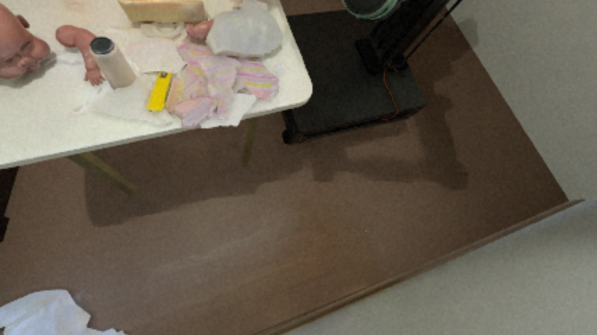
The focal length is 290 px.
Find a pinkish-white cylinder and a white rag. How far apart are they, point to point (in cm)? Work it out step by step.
Pinkish-white cylinder: at (99, 46), depth ≈ 48.5 cm
White rag: at (34, 327), depth ≈ 99.9 cm
Gap across the image ≈ 96.9 cm
Depth gap = 99.9 - 48.5 = 51.4 cm
Straight-line distance = sqrt(gap across the image^2 + depth gap^2) = sqrt(96.9^2 + 51.4^2) = 109.7 cm
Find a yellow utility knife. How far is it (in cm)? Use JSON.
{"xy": [155, 97], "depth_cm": 59.2}
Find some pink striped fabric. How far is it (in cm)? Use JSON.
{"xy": [214, 74], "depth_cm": 62.3}
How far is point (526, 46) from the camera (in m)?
1.581
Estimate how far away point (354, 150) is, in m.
1.472
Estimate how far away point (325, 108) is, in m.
1.098
